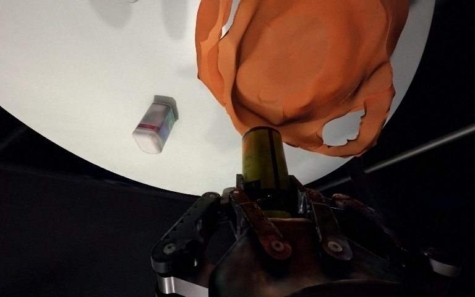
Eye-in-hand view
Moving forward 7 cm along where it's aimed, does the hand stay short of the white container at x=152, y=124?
Yes

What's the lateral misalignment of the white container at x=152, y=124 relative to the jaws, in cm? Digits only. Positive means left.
18.5

